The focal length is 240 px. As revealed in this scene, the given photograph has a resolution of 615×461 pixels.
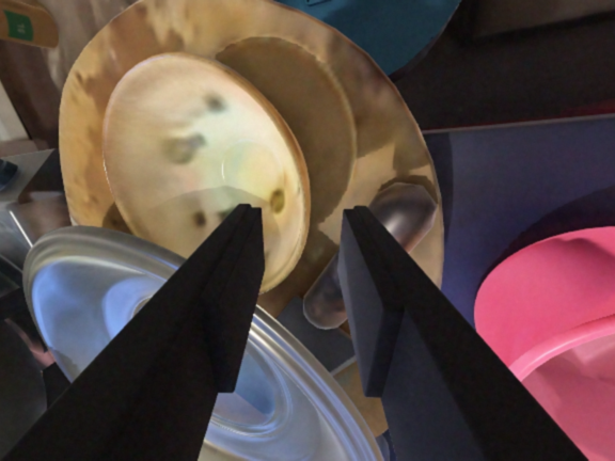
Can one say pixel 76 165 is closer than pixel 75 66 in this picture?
No

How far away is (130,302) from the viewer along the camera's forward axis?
0.225 metres

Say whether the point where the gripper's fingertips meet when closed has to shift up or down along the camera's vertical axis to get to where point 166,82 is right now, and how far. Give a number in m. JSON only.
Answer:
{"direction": "up", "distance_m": 0.070}

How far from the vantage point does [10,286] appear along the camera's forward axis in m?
0.306

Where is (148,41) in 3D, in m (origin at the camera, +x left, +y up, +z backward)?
(0.100, 0.119, -0.149)

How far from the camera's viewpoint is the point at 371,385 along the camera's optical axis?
0.141 feet

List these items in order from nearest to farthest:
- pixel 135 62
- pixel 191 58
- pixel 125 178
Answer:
1. pixel 191 58
2. pixel 125 178
3. pixel 135 62

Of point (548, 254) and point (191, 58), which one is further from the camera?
point (548, 254)

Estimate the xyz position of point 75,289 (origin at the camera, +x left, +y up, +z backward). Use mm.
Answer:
(201, -52, -201)

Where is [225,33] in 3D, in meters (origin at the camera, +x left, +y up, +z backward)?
(0.046, 0.110, -0.133)

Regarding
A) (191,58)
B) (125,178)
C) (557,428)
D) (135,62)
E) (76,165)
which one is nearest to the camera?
(557,428)

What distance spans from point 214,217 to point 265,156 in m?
0.056

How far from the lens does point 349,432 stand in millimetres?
128

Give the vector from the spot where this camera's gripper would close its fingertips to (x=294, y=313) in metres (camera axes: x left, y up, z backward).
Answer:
(0.009, -0.065, -0.121)

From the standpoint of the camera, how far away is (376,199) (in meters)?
0.131

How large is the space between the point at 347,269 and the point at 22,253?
380mm

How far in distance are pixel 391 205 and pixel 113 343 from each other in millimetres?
118

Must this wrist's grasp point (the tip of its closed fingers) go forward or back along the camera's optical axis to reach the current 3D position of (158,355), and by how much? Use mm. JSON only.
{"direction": "back", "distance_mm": 51}

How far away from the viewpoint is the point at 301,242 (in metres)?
0.103

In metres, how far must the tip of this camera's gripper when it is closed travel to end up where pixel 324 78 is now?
0.098

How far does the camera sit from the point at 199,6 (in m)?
0.132

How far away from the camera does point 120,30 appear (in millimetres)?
152

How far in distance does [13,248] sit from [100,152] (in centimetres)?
18.6

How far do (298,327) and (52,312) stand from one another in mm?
228

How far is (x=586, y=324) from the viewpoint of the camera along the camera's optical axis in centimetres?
11.5

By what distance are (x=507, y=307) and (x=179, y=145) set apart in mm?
236
